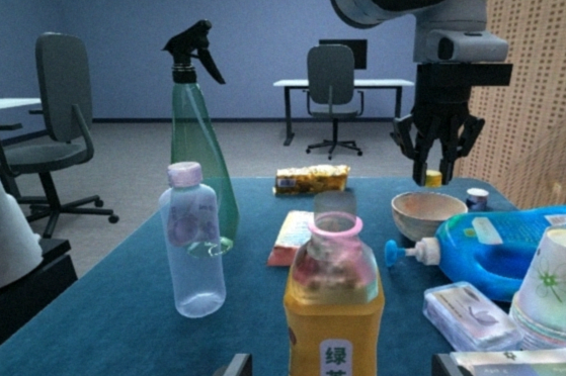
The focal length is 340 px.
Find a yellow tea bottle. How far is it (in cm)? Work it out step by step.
Pixel: (320, 342)
Edges: (283, 302), (384, 302)
Span in the image = 384 - 283 = 101 px
True span ≈ 6.0 cm
Depth = focal length · true span / span in the image = 340 · 6.0 / 101 = 20.2 cm
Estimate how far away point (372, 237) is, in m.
0.563
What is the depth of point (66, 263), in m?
0.513
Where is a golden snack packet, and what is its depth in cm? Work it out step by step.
Pixel: (299, 184)
Edges: (275, 181), (347, 178)
Span in the image = √((347 - 275)² + (181 - 178)²) = 72 px
True span ≈ 15.2 cm
Depth = focal length · true span / span in the image = 340 · 15.2 / 72 = 71.8 cm
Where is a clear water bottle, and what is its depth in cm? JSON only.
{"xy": [197, 208], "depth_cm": 33.9}
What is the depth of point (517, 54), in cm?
101.9
